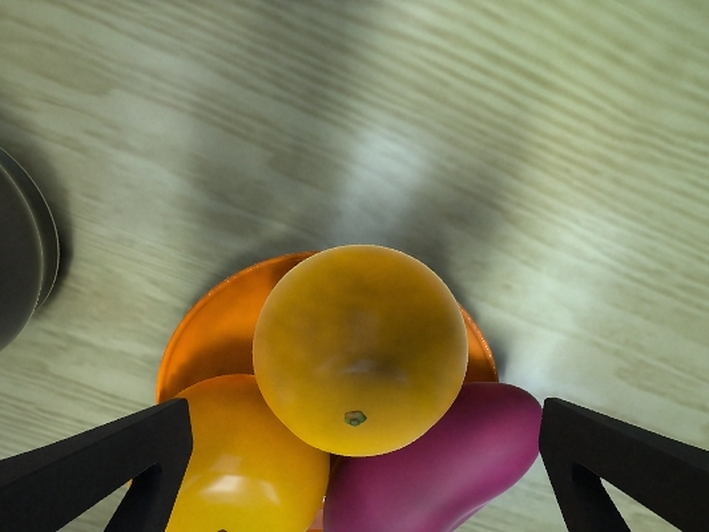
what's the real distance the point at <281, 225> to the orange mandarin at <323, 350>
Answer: 7.7 cm
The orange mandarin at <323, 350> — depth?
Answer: 11.4 cm
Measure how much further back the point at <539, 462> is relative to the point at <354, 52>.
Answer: 5.4 cm
